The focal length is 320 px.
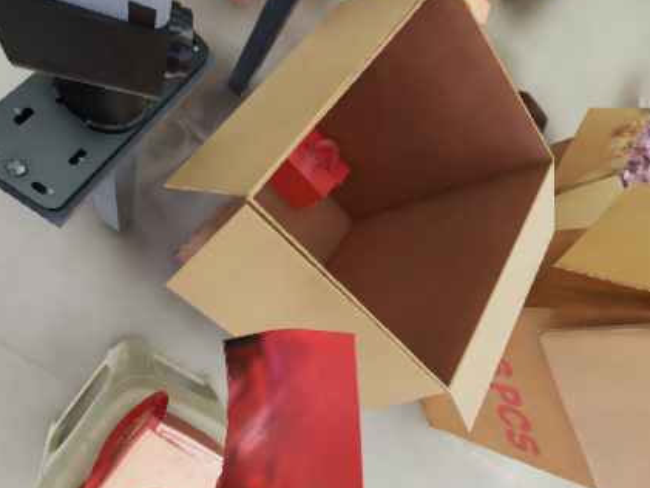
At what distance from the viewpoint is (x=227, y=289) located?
13.71 inches

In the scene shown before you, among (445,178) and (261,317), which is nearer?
(261,317)

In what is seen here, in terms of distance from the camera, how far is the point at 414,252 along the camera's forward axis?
667 millimetres

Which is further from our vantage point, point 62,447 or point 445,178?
point 445,178

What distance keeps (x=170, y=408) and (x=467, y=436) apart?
92.7 centimetres

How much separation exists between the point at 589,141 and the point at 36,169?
1.688m

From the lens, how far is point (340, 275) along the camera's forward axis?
32.08 inches

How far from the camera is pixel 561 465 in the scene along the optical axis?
75.8cm

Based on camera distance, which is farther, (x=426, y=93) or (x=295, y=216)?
(x=295, y=216)

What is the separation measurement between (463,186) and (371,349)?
0.477m

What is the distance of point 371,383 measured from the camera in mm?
408

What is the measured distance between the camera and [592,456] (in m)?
0.614

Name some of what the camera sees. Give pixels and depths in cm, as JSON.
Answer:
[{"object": "red gift box", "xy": [286, 481], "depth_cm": 11.5}, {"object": "open carton", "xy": [482, 230], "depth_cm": 57.6}, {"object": "low stool", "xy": [105, 408], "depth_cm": 38.0}]

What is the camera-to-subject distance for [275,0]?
2.062ft

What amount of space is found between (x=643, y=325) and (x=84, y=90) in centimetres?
73.4

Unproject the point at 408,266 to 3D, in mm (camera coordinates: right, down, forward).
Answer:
(157, 49, 646)

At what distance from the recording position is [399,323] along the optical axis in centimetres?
54.1

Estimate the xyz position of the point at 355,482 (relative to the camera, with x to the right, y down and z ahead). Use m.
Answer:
(0.012, 0.091, 0.116)
